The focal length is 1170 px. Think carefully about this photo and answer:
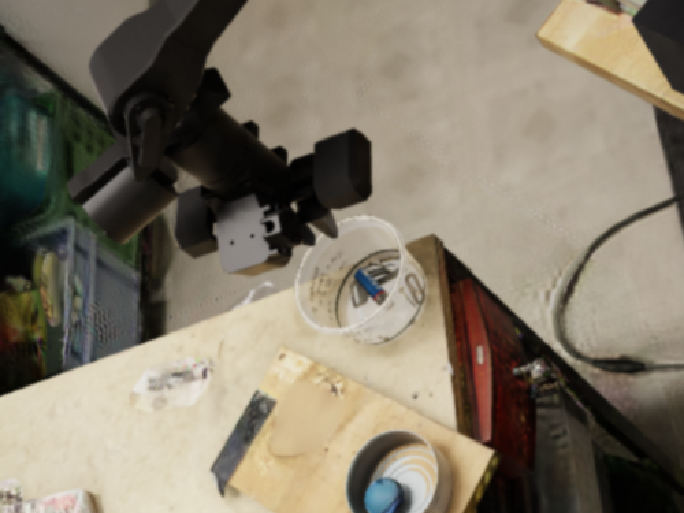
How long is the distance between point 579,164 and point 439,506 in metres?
1.343

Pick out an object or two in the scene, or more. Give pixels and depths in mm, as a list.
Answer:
- wooden board [272,434]: 1082 mm
- transparent round container [326,275]: 1109 mm

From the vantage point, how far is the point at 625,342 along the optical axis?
6.454 feet

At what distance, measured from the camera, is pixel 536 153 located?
7.356 feet

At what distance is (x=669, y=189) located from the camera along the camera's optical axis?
204.8 cm

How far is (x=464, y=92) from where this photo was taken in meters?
2.412

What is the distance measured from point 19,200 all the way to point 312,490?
145.6cm

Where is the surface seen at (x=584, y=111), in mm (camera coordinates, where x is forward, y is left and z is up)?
(2223, -465, 278)

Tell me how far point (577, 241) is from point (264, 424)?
1.146 meters

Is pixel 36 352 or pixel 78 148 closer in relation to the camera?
pixel 36 352

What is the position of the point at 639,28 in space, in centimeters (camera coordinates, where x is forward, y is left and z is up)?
(109.2, -28.0, 21.5)

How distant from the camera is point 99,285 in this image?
2401 millimetres

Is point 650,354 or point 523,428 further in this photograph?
point 650,354

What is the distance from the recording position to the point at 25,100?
2.439 metres

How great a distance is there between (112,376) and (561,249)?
3.556 ft

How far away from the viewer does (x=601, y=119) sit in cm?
219.4

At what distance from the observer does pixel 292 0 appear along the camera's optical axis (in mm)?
2839

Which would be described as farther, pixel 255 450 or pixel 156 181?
pixel 255 450
